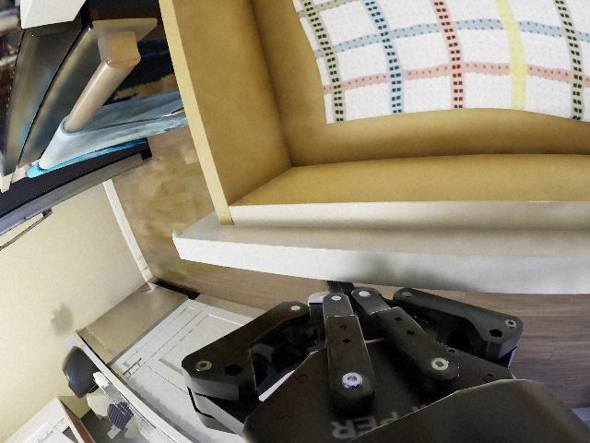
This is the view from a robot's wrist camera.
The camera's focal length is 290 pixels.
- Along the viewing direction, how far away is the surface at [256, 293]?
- Approx. 164.2 centimeters.
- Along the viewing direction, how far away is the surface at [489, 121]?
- Approx. 15.7 centimeters.
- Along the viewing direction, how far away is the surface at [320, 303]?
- Approx. 13.0 centimeters.
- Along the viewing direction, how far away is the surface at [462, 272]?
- Approx. 10.5 centimeters.
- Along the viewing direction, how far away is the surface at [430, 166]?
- Approx. 16.9 centimeters.
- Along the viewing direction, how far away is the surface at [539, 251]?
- Approx. 8.7 centimeters.
